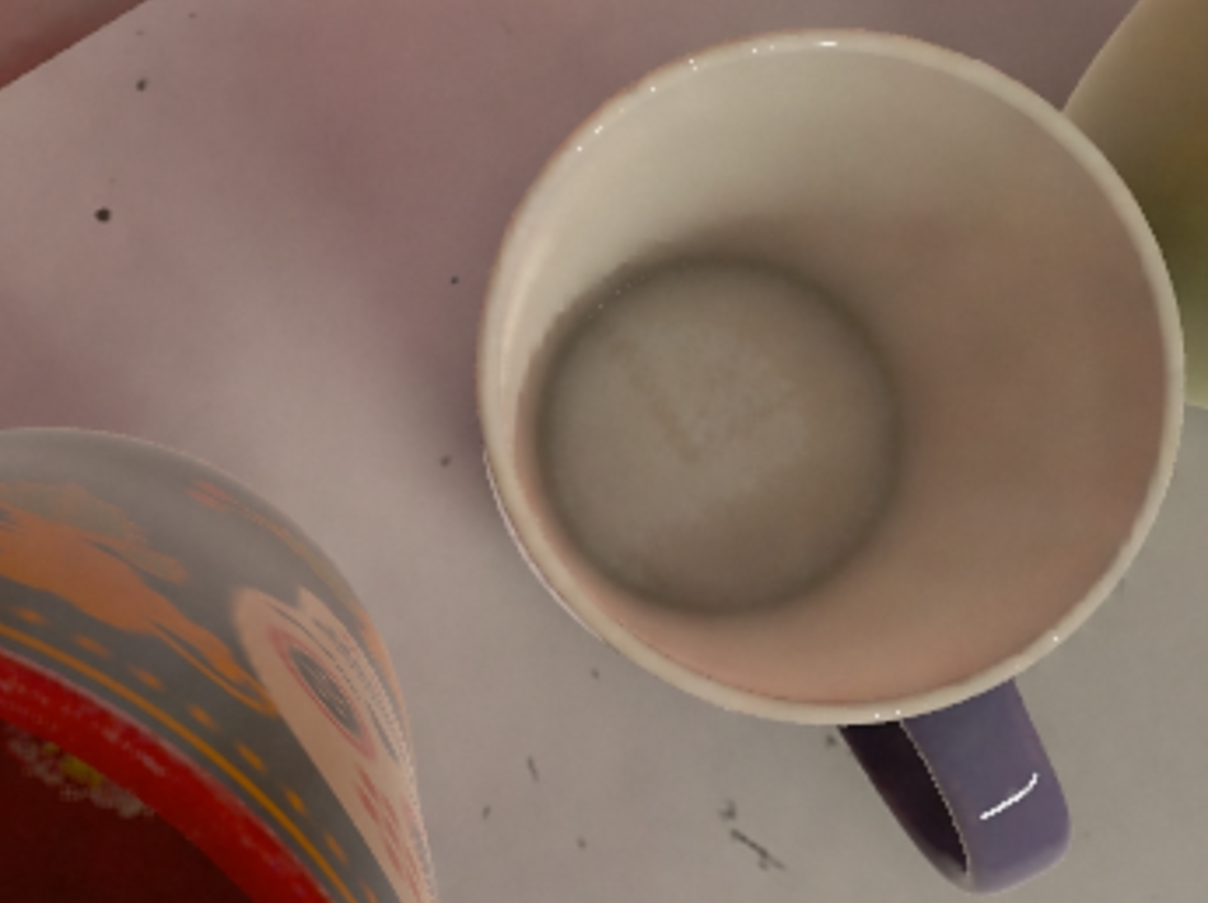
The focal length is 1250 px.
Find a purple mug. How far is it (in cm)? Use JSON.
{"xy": [747, 344], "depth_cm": 23.4}
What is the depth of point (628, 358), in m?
0.23
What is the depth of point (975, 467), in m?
0.20
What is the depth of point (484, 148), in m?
0.25
